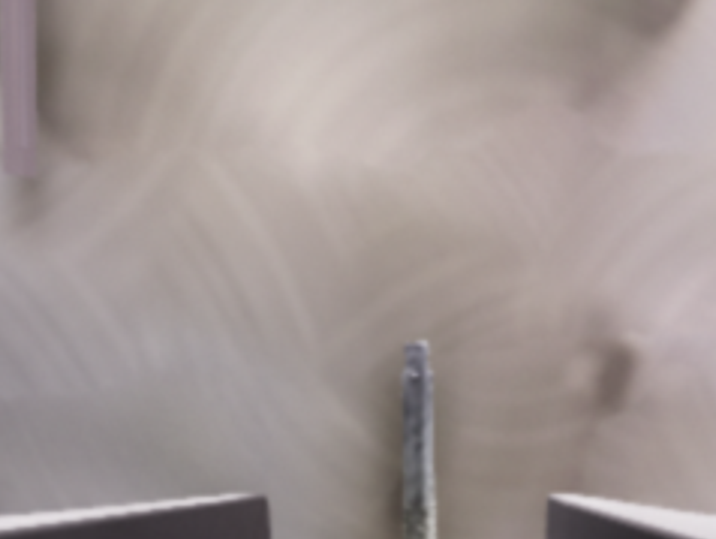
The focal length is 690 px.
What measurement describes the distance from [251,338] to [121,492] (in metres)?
0.04

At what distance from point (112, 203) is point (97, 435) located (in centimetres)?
4.0

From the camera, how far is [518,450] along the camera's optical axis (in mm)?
113

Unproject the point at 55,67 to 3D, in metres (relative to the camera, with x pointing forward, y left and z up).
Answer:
(0.120, 0.045, 0.030)

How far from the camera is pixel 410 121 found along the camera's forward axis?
0.11 m

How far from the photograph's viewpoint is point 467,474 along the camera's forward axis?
0.378 feet

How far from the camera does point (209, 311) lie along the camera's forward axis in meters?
0.12

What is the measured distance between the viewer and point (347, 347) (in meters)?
0.12

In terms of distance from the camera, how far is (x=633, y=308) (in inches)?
4.28

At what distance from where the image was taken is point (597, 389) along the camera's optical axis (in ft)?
0.36

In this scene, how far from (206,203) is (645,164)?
0.07 meters

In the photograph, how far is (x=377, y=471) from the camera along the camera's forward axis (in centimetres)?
11.8

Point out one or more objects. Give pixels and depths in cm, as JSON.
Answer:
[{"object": "small tap", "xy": [422, 492], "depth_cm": 11.0}]

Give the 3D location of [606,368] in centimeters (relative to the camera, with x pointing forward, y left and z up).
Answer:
(11.0, -4.2, -1.7)

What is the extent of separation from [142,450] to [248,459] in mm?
18

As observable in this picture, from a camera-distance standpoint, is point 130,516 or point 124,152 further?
point 124,152

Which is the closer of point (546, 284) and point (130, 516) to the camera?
point (130, 516)
